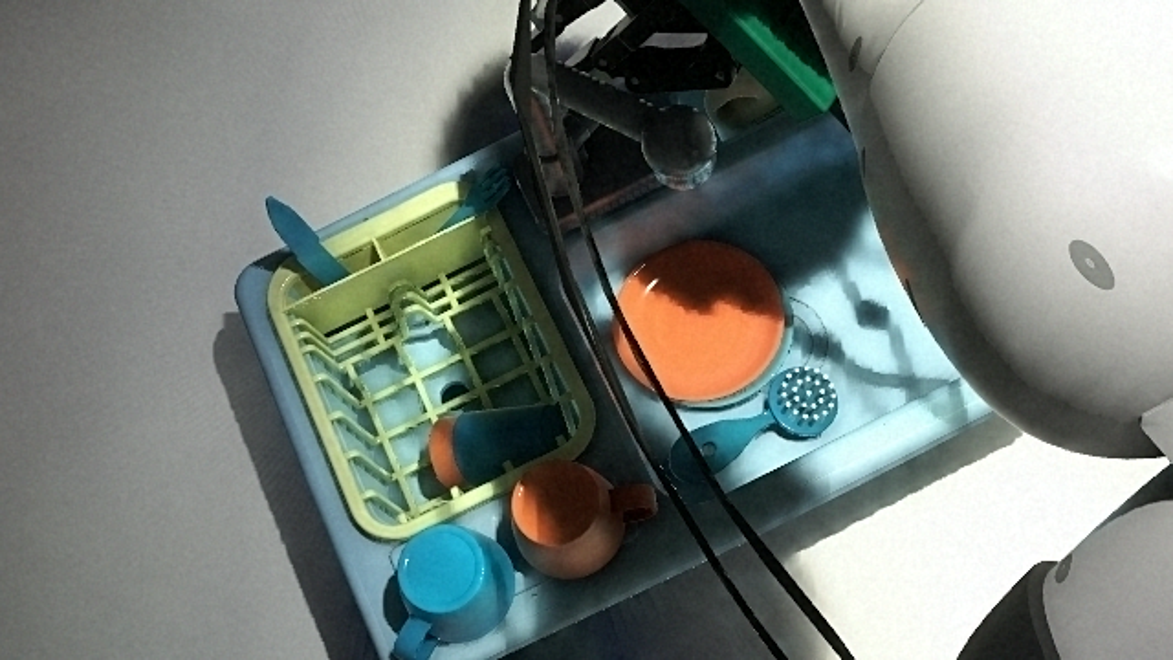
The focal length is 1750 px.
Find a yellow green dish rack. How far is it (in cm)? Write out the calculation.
Position in the image: (391, 275)
Edge pixels: (311, 416), (544, 305)
Size in the image = √((544 - 311)² + (416 - 305)²) = 258 px
Real size ≈ 14.0 cm
Distance from the camera = focal length × real size / size in the image = 1750 × 14.0 / 258 = 95.0 cm
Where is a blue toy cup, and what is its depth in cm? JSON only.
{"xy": [466, 594], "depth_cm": 86.4}
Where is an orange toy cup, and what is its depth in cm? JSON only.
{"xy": [592, 517], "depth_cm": 86.7}
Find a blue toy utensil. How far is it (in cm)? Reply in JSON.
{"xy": [794, 389], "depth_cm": 95.6}
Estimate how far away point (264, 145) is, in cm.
114.3
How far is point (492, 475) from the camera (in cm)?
95.4
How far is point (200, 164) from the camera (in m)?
1.146
